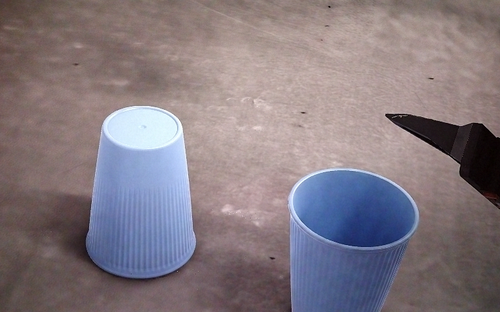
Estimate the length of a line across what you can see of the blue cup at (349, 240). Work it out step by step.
True size ≈ 7.5 cm
Edges: (290, 240), (409, 240)
Apparent size = 409 - 290 = 119 px
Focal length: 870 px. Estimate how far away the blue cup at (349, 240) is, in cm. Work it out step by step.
Distance = focal length * true size / apparent size = 870 * 7.5 / 119 = 54.8 cm
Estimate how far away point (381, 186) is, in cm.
58.1
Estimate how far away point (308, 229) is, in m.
0.529
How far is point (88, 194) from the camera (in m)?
0.709
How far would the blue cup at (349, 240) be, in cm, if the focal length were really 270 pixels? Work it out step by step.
Distance = focal length * true size / apparent size = 270 * 7.5 / 119 = 17.0 cm
